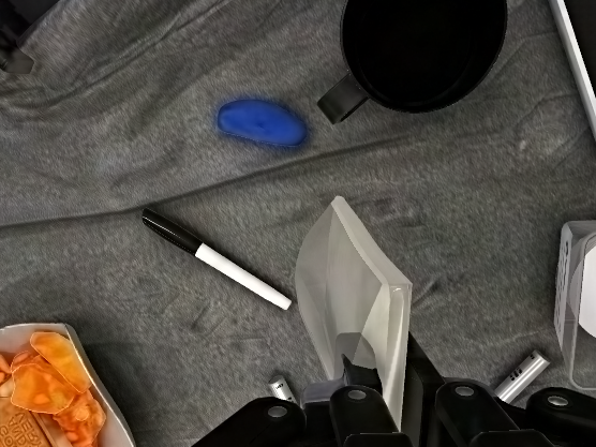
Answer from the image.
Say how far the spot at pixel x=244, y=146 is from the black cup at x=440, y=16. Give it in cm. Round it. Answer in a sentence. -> A straight line from the spot at pixel x=244, y=146 to the black cup at x=440, y=16 would be 16 cm long.
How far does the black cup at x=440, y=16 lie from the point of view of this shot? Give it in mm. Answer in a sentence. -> Seen from the camera, the black cup at x=440, y=16 lies at a depth of 365 mm.
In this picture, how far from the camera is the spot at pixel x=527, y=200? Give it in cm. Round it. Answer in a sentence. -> From where the picture was taken, the spot at pixel x=527, y=200 is about 40 cm away.
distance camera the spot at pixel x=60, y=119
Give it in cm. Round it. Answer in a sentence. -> The estimated depth of the spot at pixel x=60, y=119 from the camera is 45 cm.
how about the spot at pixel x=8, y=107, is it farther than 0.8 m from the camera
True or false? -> False
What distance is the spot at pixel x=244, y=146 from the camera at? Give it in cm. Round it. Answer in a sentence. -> The spot at pixel x=244, y=146 appears at a camera distance of 43 cm.
